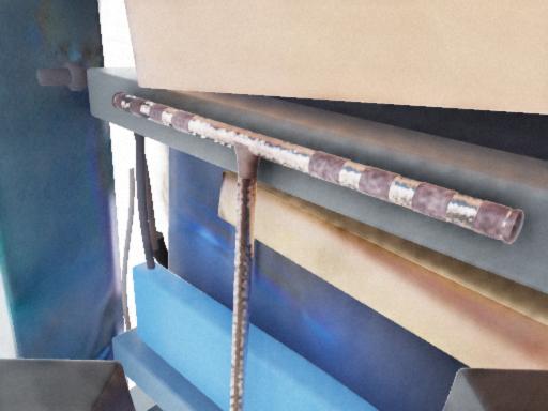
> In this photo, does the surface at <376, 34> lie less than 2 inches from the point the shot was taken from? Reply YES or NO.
NO.
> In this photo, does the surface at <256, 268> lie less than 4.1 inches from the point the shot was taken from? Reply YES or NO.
NO.
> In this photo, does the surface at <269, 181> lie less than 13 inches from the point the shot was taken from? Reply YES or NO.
YES.
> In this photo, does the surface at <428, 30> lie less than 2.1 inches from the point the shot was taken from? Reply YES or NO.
NO.
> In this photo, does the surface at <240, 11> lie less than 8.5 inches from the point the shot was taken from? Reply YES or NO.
YES.
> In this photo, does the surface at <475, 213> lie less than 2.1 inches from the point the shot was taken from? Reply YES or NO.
NO.
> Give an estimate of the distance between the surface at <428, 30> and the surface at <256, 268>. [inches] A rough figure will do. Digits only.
6
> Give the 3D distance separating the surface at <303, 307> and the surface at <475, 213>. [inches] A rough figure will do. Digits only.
5
